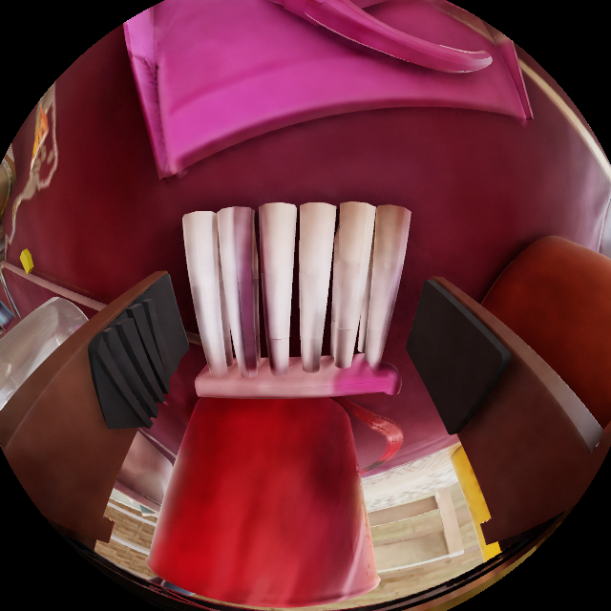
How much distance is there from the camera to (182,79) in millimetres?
41

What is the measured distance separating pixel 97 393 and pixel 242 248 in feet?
0.17

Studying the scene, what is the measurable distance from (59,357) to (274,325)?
55mm

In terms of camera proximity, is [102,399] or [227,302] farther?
[227,302]

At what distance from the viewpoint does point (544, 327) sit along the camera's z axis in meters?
0.05

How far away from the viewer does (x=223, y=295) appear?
2.92 inches

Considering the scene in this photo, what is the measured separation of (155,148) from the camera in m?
0.05

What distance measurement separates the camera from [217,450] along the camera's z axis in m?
0.07

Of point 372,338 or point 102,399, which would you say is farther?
point 372,338

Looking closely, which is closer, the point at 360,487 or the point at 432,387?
the point at 432,387

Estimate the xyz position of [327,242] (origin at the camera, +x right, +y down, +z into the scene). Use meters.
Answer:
(0.006, -0.017, 0.063)

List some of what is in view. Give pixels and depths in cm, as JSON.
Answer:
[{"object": "white bristled brush", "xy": [236, 283], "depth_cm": 6.3}, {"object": "red cup", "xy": [229, 507], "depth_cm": 4.7}, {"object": "thin wooden stick", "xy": [71, 296], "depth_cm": 7.4}]

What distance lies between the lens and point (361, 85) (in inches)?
1.82

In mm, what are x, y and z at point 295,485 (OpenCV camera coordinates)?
(-3, 57, 58)

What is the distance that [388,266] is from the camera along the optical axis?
0.06 meters

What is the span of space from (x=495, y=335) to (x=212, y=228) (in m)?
0.08

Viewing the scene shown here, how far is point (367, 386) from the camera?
69mm

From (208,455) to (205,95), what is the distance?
0.12 m
